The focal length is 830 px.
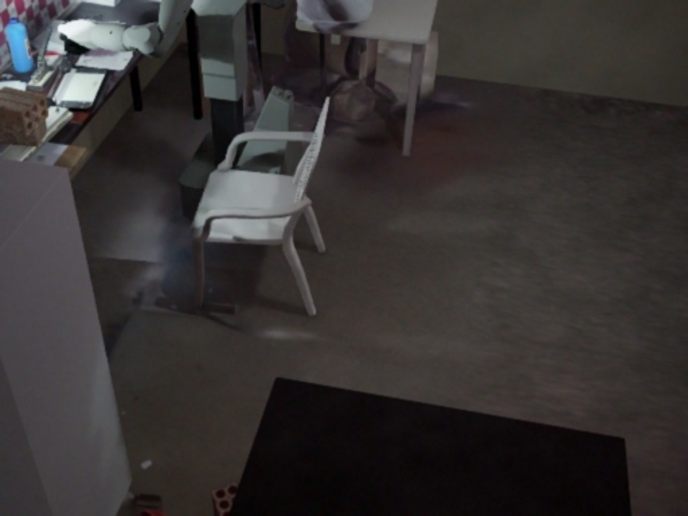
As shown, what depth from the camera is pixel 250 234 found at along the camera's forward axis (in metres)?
3.33

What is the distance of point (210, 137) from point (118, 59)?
2.367 ft

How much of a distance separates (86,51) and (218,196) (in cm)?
80.3

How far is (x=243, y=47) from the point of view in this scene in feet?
11.95

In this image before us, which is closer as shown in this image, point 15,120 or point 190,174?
point 15,120

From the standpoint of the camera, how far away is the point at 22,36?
3333 millimetres

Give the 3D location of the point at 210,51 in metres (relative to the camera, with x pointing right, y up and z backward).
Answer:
(-0.571, 0.882, -3.536)

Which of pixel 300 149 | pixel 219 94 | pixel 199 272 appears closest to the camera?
pixel 199 272

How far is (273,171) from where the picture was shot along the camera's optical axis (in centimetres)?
372.5

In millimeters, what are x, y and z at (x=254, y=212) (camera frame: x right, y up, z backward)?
(-341, 172, -3156)

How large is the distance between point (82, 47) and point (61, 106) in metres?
0.37

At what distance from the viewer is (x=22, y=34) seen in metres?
3.33

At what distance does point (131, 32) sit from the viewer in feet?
10.18

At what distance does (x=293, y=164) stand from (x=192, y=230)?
811 mm

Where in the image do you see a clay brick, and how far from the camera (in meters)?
(15,109), 2.711 meters

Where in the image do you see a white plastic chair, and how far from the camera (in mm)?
(235, 221), 3392 mm

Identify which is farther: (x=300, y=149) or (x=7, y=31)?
(x=300, y=149)

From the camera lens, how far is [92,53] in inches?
139.08

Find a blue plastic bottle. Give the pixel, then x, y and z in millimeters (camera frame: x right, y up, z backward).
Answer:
(14,31), at (-1319, 905, -3307)

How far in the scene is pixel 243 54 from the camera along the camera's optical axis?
3658mm
